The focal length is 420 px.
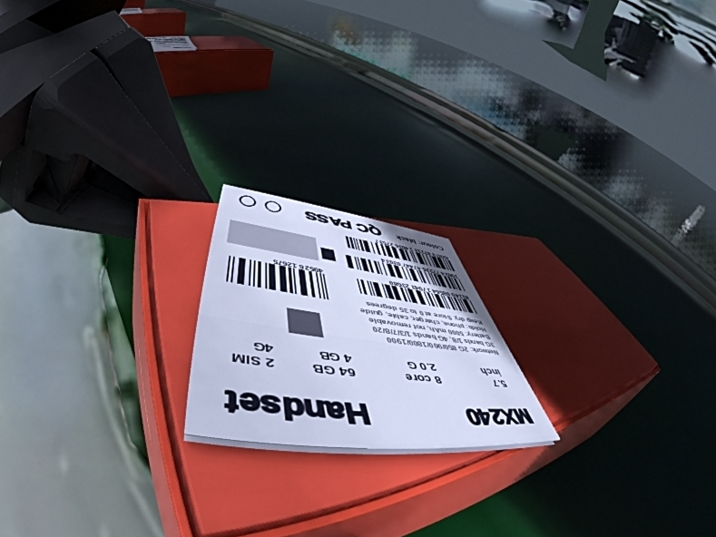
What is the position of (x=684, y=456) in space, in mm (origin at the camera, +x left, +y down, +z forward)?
(-178, 102, 163)

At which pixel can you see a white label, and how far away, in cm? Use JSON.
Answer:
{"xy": [315, 297], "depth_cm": 9.1}

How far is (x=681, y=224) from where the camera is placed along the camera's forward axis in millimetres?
437

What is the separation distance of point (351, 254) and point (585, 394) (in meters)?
0.078

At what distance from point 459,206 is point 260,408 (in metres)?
0.280

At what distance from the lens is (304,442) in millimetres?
60

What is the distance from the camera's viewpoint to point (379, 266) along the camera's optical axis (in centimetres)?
11.2

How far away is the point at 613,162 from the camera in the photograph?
0.565 meters

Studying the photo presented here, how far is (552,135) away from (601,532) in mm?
578

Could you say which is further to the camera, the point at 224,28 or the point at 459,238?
the point at 224,28

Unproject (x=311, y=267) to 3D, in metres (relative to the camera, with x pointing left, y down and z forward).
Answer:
(0.011, 0.000, 0.100)

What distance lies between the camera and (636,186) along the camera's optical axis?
0.501m

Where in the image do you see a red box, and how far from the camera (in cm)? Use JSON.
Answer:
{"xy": [441, 498], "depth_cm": 7.9}

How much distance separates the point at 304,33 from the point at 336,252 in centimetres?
89.9

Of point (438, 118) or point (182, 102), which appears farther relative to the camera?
point (438, 118)

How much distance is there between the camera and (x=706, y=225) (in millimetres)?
485

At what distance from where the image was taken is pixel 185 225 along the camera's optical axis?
99 millimetres

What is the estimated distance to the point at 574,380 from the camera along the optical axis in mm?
108

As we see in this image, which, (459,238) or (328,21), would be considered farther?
(328,21)
